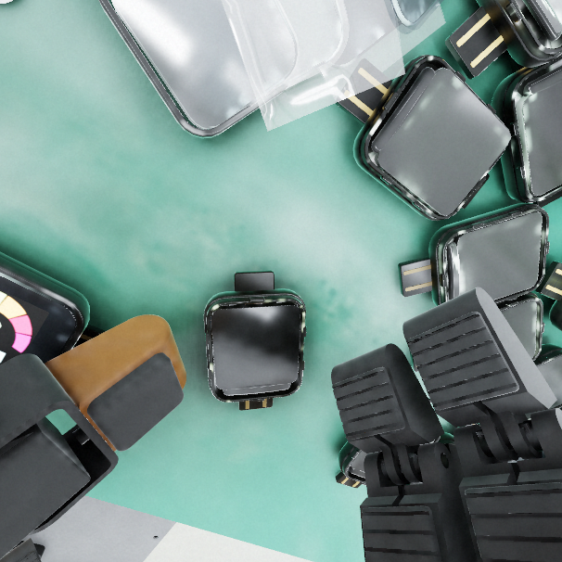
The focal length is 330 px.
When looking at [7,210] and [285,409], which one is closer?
[7,210]

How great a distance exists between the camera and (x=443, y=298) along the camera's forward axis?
118mm

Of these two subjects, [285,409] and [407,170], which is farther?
[285,409]

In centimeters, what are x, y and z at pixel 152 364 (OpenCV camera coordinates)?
(-3.2, 2.1, 8.2)

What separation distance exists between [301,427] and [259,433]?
0.019 meters

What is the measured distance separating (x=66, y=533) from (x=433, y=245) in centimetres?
82.0

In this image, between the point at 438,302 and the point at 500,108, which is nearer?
the point at 500,108

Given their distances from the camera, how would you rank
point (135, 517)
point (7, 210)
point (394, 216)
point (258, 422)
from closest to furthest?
point (7, 210)
point (394, 216)
point (258, 422)
point (135, 517)

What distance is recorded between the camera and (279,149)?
0.328ft

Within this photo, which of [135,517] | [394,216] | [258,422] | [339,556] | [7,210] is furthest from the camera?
[135,517]

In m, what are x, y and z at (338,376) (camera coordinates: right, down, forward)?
(0.020, 0.033, 0.111)

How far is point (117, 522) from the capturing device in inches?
24.14

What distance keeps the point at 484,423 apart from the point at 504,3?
108 millimetres

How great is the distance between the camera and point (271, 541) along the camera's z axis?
0.166 m

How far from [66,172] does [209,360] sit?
0.230ft

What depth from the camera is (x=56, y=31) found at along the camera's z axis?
0.266 ft

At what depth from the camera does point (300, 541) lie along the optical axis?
171 millimetres

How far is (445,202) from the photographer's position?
0.103m

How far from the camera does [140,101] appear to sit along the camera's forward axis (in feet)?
0.293

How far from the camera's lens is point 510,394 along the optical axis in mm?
76

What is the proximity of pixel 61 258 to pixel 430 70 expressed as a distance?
0.119 metres

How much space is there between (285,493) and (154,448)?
2.64 inches

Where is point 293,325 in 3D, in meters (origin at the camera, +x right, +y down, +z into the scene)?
(0.004, 0.015, 0.111)
